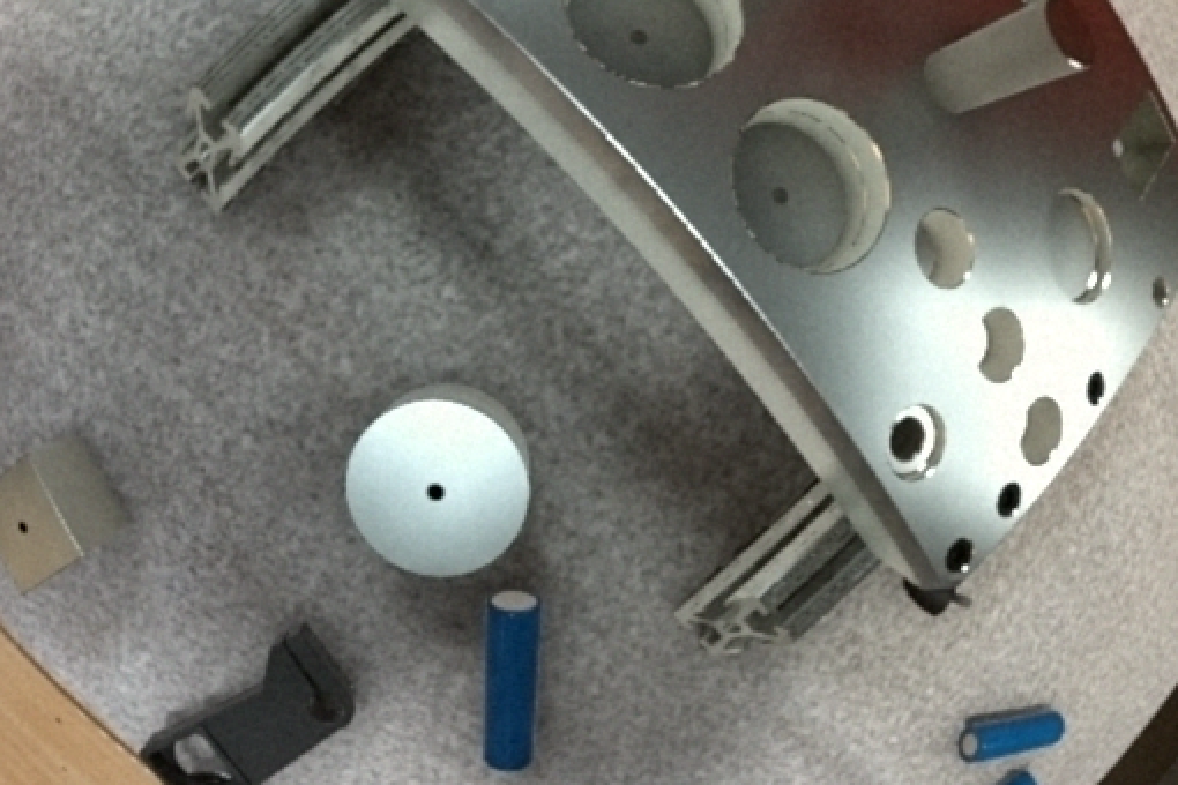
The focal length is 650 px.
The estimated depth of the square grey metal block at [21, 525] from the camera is 17 centimetres.
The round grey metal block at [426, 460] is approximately 5 centimetres in width.
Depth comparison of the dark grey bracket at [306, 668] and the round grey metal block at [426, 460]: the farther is the dark grey bracket.
